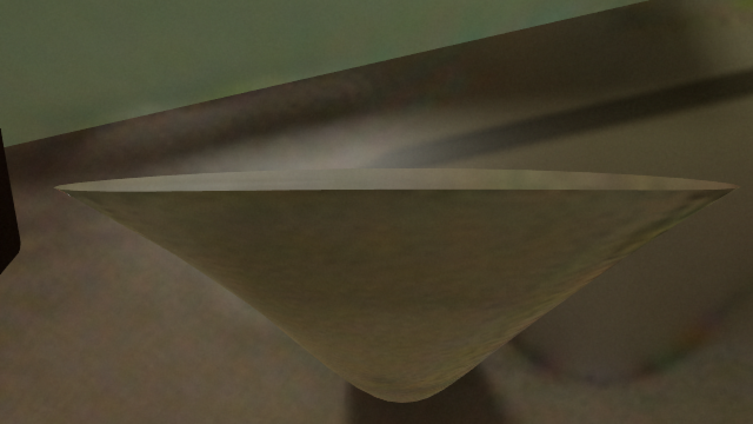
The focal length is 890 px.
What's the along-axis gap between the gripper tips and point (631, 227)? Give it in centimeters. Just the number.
0.5

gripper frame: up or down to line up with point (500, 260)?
down

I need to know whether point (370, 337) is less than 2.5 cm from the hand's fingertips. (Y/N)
N

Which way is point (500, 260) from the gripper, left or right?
right

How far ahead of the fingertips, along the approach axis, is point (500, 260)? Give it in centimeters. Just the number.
1.1

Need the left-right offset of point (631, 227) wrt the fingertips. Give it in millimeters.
24 right

